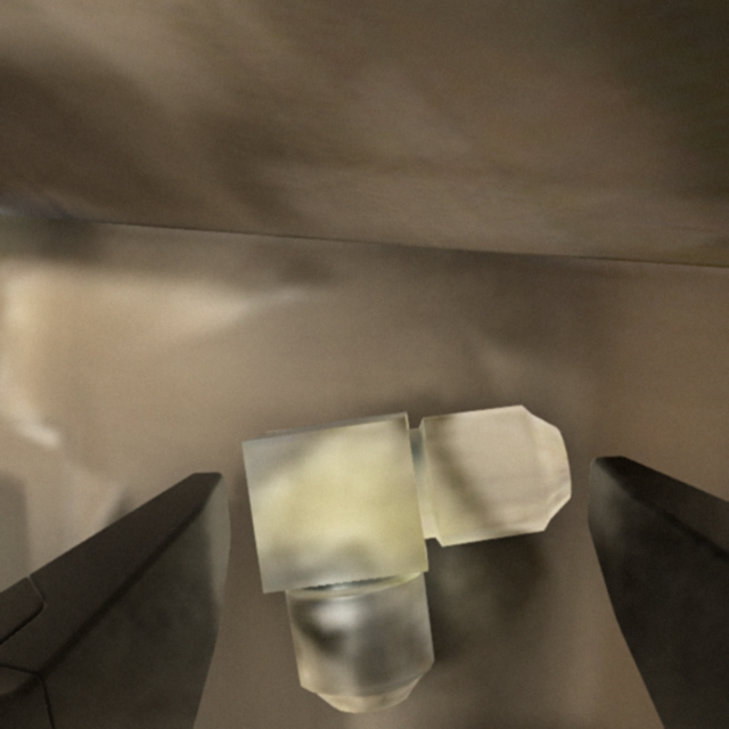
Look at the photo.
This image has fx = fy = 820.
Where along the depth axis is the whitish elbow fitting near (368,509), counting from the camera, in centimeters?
10.1 cm
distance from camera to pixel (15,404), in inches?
4.8 in
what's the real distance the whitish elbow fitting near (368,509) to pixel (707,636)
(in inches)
1.6 in
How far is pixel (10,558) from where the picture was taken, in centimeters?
12.3 cm
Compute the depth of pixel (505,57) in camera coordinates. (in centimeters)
5.1 cm
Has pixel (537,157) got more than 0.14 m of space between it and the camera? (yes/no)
no
